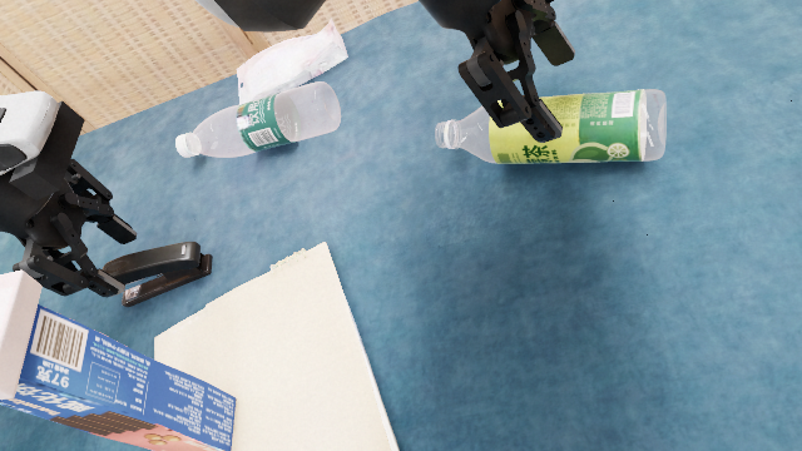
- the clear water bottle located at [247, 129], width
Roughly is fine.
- approximately 6 cm
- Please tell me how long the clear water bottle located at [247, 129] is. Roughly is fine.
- approximately 21 cm
